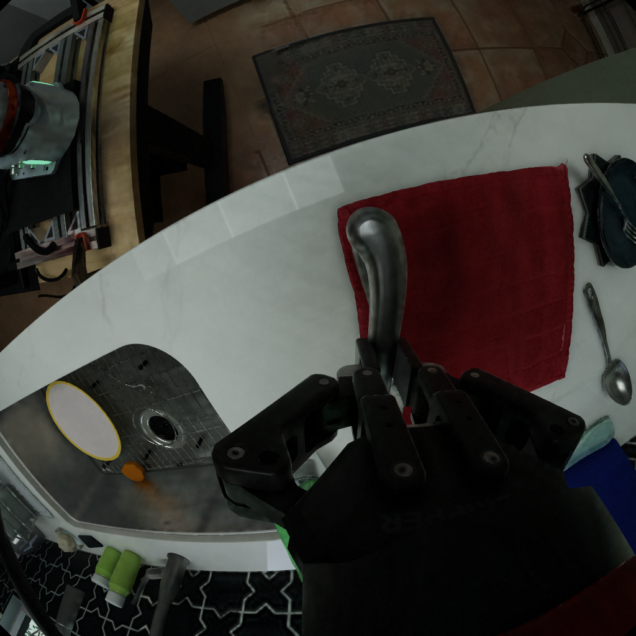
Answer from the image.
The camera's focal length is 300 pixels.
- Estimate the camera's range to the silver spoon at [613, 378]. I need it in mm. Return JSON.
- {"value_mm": 308}
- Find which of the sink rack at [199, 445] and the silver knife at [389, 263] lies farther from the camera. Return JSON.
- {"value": "sink rack"}
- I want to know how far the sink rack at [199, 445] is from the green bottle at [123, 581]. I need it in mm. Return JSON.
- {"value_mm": 452}
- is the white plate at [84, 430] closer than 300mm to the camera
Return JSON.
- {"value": false}
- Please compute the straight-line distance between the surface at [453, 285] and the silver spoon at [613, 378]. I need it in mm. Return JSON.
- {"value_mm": 359}
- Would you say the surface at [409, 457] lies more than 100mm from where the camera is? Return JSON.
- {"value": false}
